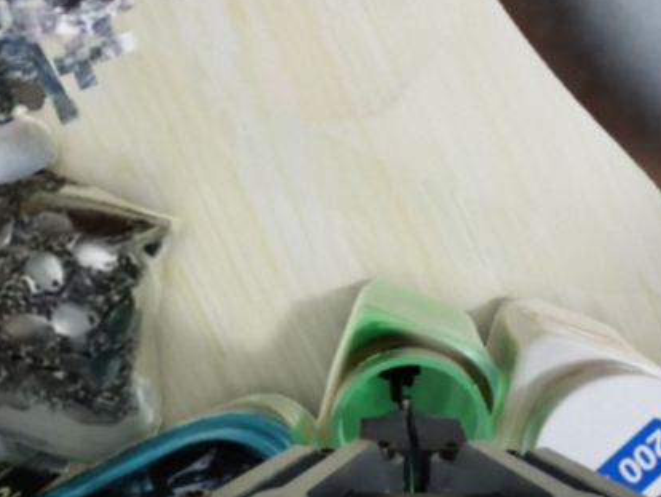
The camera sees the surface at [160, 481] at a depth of 279 millimeters.
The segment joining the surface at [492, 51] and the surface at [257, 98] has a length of 107 millimeters.
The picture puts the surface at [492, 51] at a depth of 303 millimeters.
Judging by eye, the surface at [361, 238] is 311 millimeters from the camera.
